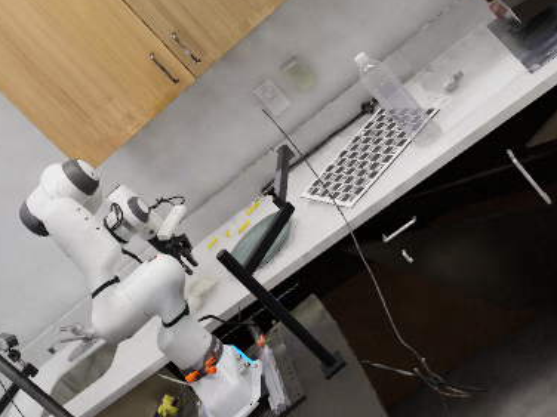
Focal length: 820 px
Distance from camera: which is greater, the surface at (212, 148) or the surface at (313, 286)?

surface at (212, 148)

How far do you reckon the bottle at pixel (399, 107) is from the beige cloth at pixel (205, 284) in m? Just the number.

0.82

Given the bottle at pixel (399, 107) and the beige cloth at pixel (205, 284), return the one farther from the camera.

beige cloth

